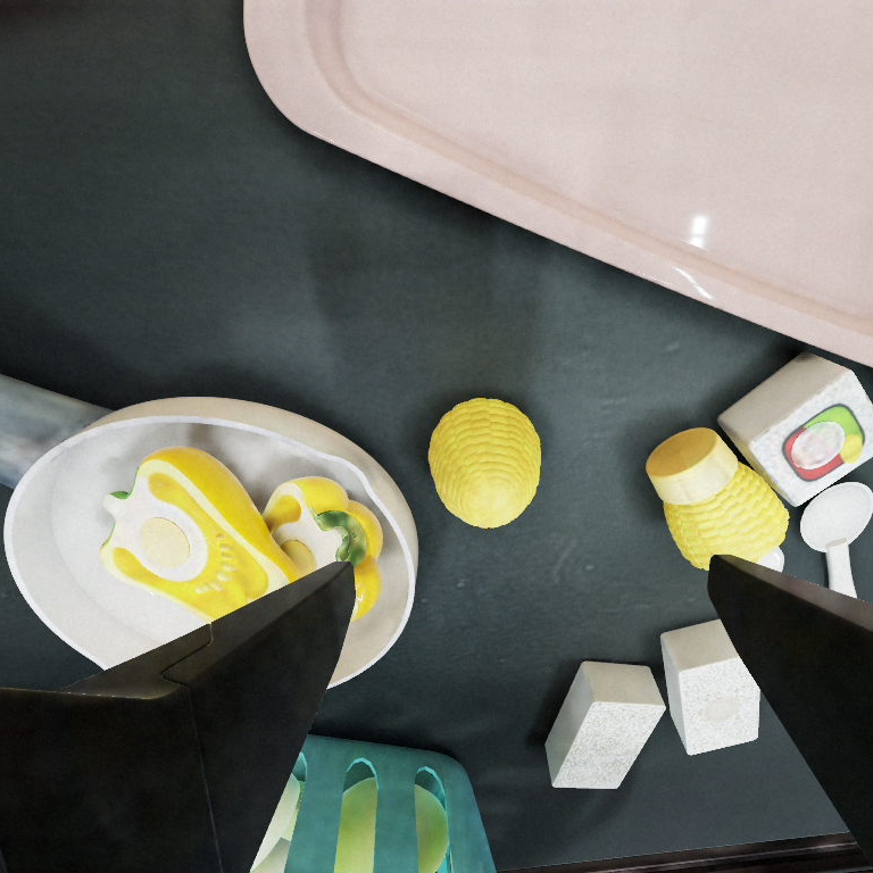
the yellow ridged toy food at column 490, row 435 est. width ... 1.4 inches
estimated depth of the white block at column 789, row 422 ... 5.7 inches
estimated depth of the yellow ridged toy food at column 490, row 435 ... 5.4 inches
